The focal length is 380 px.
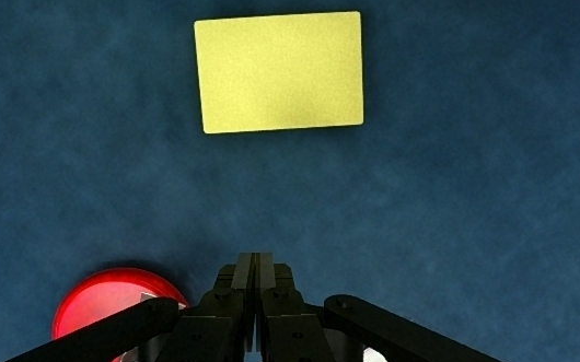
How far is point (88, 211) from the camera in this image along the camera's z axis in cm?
25.3

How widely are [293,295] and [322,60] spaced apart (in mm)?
153

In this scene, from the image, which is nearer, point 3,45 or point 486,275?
point 3,45

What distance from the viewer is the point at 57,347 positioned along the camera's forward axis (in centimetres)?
8.6

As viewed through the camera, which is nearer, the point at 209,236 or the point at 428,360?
the point at 428,360

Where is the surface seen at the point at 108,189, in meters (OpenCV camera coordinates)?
(-0.123, 0.006, 0.252)

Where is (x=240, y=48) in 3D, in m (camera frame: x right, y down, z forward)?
(-0.029, -0.078, 0.219)

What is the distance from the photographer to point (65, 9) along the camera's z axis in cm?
23.4

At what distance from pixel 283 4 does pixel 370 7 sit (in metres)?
0.056

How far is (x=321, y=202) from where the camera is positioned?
0.263 meters

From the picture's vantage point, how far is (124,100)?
24.4cm

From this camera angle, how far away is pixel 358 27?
0.728 feet

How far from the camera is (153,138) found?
9.81 inches

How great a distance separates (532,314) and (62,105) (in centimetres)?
36.0

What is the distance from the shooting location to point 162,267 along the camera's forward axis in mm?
262

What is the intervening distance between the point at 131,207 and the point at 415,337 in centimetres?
21.4

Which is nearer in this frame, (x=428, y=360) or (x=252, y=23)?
(x=428, y=360)
